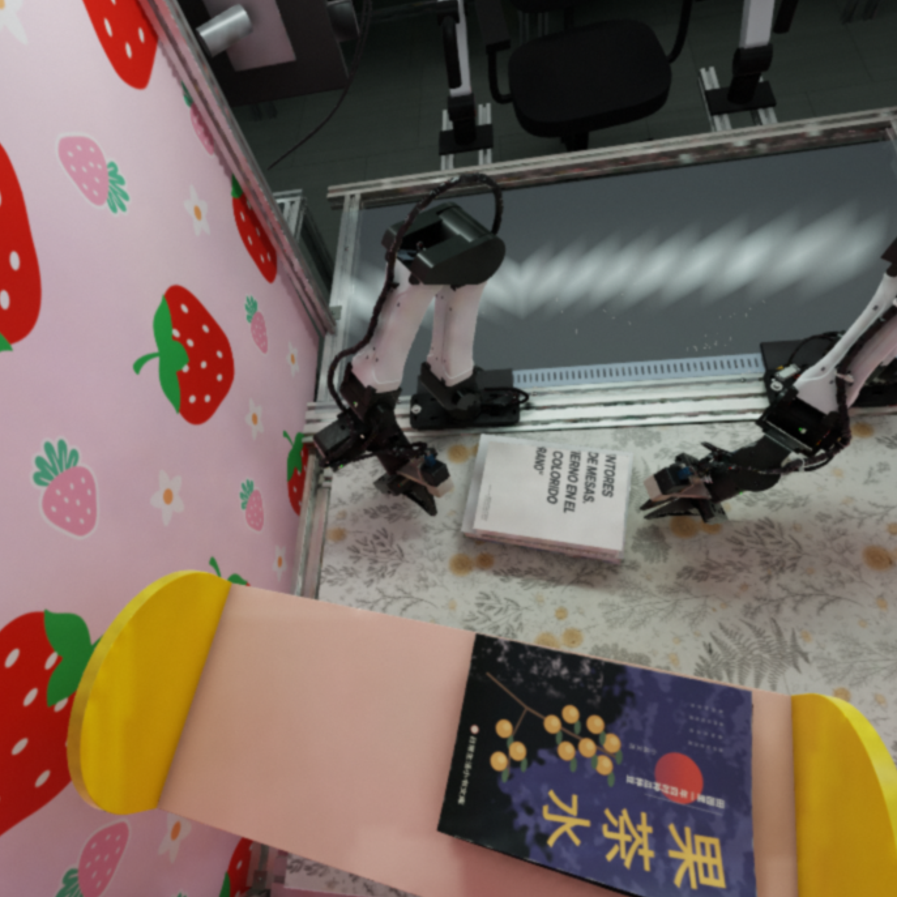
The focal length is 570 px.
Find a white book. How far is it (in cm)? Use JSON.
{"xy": [538, 490], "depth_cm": 88.5}
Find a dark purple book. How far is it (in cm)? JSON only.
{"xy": [671, 763], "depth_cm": 40.2}
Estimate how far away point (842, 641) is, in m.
0.786
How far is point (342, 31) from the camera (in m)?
0.738
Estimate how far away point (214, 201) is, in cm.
80.3
